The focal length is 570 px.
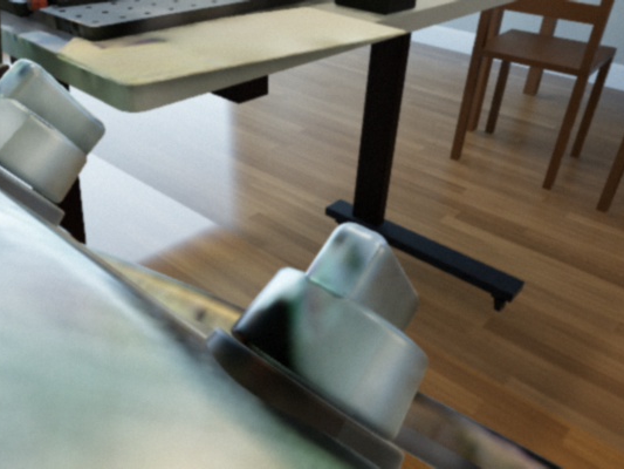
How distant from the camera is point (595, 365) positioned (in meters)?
1.427

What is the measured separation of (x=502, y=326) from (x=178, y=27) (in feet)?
4.190

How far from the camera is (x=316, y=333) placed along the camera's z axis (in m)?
0.110

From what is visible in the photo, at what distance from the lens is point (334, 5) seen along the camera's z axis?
0.623 metres

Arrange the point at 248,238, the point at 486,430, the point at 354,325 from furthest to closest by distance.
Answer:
the point at 248,238
the point at 486,430
the point at 354,325

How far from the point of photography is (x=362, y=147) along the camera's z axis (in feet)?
5.363

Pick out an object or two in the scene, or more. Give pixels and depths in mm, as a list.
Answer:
- pale yellow slab [163, 61]: 414 mm
- stove knob [24, 120]: 180 mm

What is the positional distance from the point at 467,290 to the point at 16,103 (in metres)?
1.578

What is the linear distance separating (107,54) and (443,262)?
129.6 cm

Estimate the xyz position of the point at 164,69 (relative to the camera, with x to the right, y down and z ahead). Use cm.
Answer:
(-10.5, -11.7, 39.9)

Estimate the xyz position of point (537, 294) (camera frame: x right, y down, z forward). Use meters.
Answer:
(0.645, 0.173, 1.651)

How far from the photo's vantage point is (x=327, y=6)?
617 millimetres

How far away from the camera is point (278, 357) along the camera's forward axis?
0.109 meters

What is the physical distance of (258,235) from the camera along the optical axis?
182.4cm

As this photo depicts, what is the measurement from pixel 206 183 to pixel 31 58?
5.395 ft

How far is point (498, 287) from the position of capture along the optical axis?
150.6 cm

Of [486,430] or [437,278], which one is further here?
[437,278]

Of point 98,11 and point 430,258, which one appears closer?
point 98,11
